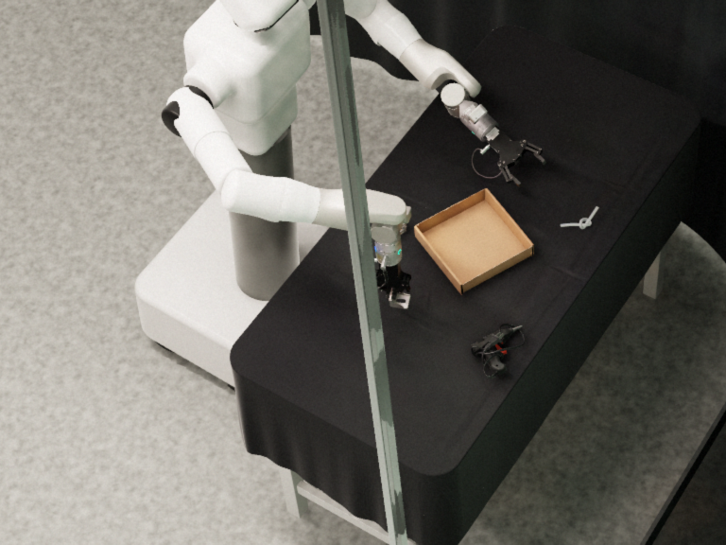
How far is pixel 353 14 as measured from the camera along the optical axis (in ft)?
14.940

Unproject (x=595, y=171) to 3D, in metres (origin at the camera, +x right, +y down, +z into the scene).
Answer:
(0.554, -0.240, 4.540)

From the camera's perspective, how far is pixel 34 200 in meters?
5.549

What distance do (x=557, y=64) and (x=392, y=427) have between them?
222.4cm

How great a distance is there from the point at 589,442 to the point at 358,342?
3.072 ft

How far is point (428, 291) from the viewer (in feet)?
14.342

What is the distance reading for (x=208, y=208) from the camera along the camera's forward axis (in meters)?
5.157

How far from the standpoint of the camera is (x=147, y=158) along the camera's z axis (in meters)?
5.612

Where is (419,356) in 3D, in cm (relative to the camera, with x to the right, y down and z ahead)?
(12.6, 18.7, 427.2)

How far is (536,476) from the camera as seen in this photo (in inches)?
193.53

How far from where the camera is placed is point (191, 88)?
13.605 feet

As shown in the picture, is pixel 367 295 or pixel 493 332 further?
pixel 493 332

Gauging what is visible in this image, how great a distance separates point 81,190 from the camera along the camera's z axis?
5.558 m

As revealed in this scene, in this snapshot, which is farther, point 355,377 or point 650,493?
point 650,493

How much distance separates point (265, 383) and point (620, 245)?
90.3cm

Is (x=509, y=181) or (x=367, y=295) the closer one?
(x=367, y=295)

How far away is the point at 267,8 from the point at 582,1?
1.213 m
